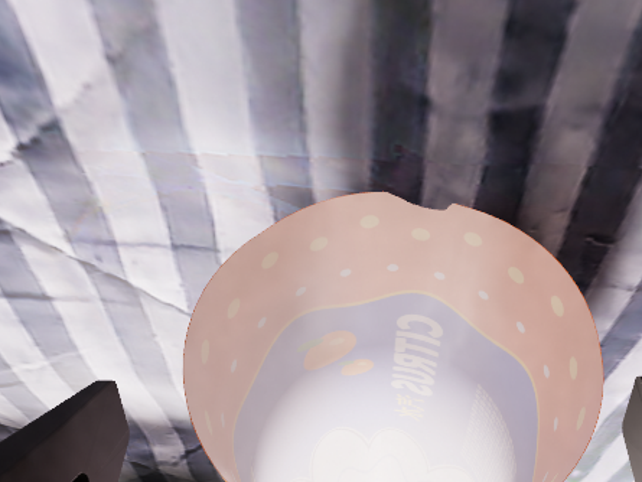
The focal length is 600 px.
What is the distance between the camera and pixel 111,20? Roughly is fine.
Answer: 9 cm
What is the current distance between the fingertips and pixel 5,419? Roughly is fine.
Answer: 15 cm
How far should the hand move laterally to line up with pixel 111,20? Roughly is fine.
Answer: Left: 4 cm
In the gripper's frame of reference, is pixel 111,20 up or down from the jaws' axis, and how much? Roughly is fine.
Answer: Up: 6 cm
